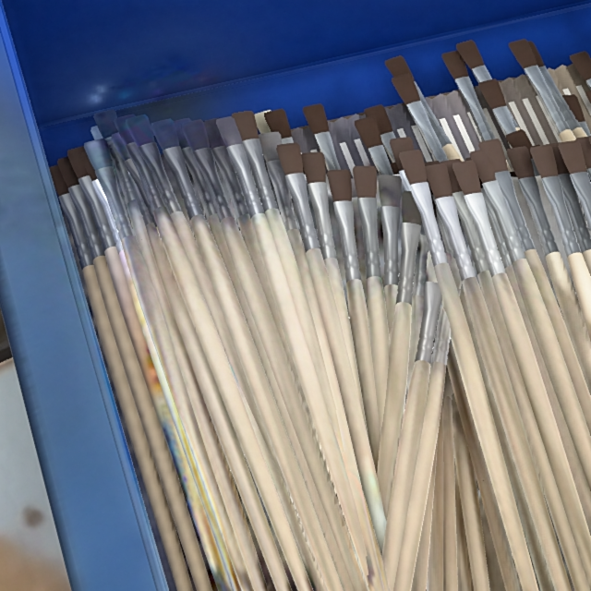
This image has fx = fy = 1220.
The brush at pixel x=369, y=401 has a depth from the camera of 0.33 metres.
From the viewpoint of this photo, pixel x=520, y=162 is 0.38 metres away.
Of pixel x=343, y=358 and pixel x=233, y=90, the one in front from the camera's view is pixel x=343, y=358.
The 3D distance between pixel x=357, y=579 and the brush at pixel x=369, y=401 comes to 0.05 metres.
The 3D distance between pixel x=343, y=358 and pixel x=59, y=156 comes to 0.14 metres.
